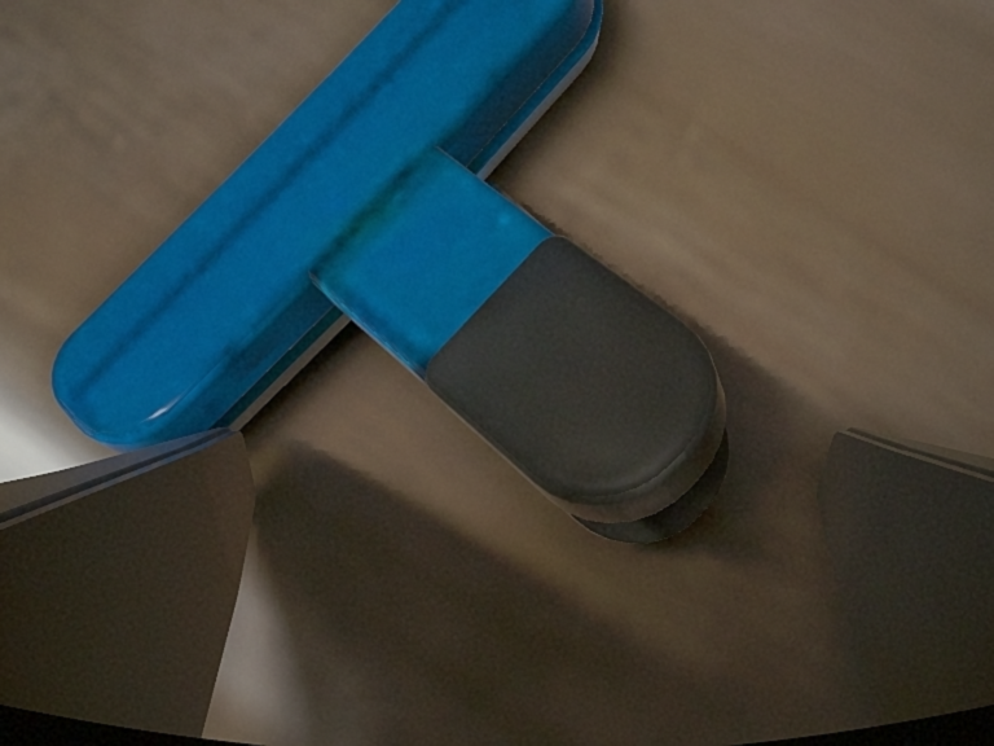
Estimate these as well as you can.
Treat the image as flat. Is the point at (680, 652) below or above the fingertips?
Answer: below
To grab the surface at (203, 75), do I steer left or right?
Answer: left
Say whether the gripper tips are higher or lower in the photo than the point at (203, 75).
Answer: lower
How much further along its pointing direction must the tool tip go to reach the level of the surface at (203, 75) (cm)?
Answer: 4 centimetres
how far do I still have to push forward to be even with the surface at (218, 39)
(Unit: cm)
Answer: 5 centimetres
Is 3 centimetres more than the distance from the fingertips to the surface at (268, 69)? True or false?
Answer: false
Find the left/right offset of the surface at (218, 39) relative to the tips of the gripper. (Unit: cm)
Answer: left by 4 centimetres
